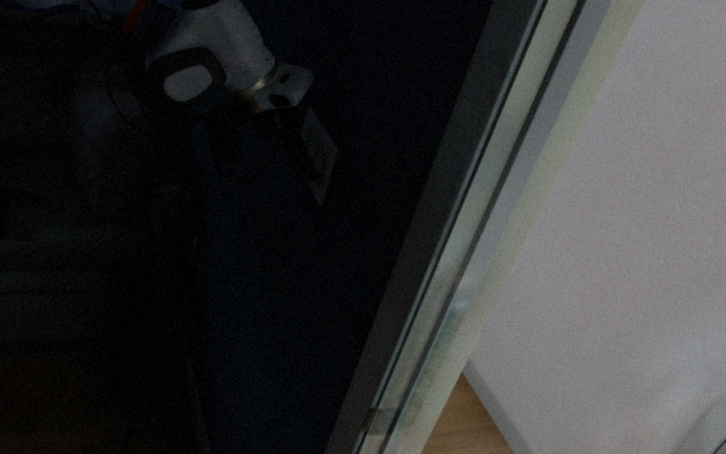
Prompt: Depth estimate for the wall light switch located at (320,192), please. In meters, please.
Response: 1.10 m

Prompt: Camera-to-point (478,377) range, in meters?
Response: 2.43 m

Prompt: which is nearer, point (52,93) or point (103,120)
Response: point (103,120)

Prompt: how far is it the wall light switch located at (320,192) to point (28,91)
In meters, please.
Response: 1.57 m

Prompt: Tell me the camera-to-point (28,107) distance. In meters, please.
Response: 2.16 m

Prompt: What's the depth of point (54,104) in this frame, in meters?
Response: 2.25 m

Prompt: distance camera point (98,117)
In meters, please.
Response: 1.97 m

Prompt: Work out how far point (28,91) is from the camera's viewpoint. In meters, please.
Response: 2.16 m

